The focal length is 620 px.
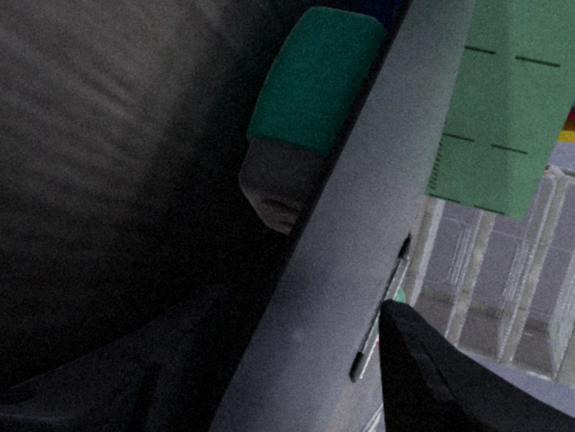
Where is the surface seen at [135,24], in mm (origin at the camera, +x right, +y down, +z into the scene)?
(-23, -29, 96)

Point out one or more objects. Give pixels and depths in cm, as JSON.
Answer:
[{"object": "grey clipboard", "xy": [390, 135], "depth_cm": 16.2}]

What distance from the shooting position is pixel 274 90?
0.142 metres

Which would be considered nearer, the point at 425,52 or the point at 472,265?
the point at 425,52

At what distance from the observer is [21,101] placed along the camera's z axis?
0.078 meters

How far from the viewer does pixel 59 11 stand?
0.080 metres

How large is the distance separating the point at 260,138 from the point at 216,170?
13mm

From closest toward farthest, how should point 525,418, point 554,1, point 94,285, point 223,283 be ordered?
point 525,418 → point 94,285 → point 223,283 → point 554,1

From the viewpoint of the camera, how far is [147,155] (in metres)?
0.109

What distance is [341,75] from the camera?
0.141 metres

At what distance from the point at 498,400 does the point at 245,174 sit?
0.249 ft

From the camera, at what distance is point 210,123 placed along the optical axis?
129 millimetres

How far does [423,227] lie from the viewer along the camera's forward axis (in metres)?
0.722

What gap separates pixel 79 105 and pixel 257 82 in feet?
0.210

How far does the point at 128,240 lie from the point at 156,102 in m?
0.025

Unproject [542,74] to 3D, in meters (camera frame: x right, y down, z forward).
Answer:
(0.140, -0.078, 0.333)

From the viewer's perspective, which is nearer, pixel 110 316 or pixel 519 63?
pixel 110 316

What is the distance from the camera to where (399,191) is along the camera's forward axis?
0.239 metres
